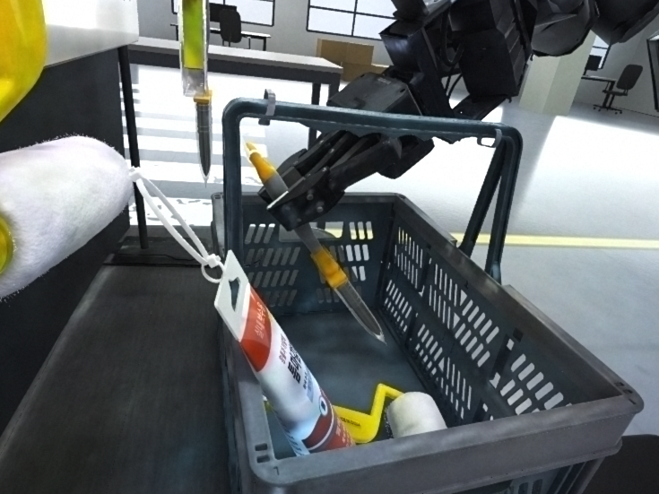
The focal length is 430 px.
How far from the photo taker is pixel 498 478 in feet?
0.653

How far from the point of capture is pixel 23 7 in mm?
129

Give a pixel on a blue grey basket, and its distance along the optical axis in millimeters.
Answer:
(263, 470), 160 millimeters

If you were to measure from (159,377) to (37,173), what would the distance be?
0.296 meters

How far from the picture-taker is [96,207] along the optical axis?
0.160 meters

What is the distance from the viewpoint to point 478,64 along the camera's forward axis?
1.118 feet

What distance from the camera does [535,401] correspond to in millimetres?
275

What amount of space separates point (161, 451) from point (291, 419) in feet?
0.566

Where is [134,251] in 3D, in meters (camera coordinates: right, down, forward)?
(-0.261, 0.006, 0.568)

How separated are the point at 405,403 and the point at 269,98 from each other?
24.5 cm

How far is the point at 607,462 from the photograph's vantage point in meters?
0.978

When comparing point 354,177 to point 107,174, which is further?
point 354,177

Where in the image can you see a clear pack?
(191, 35)

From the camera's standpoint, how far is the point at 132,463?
313 mm

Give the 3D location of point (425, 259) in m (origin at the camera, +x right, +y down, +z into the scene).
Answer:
(0.091, 0.012, 0.405)

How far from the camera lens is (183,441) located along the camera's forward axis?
334mm

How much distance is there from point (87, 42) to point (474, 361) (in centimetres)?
36.8

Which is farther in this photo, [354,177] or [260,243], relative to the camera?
[260,243]

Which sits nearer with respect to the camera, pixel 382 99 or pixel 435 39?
pixel 382 99
